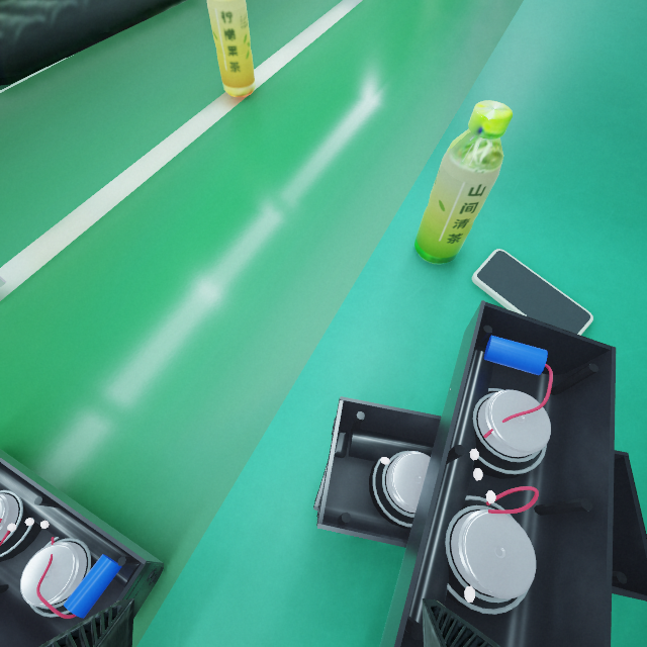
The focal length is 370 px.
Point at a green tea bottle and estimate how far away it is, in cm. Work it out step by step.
Position in the image: (464, 199)
Edges: (424, 259), (502, 103)
Apparent span = √((502 − 424)² + (259 − 103)²) = 174 px
Physical span ≈ 19.8 cm
Distance = focal length × physical span / apparent span = 370 × 19.8 / 174 = 42.1 cm
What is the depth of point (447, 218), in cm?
44.5
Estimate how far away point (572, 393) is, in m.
0.27
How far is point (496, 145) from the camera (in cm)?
37.7
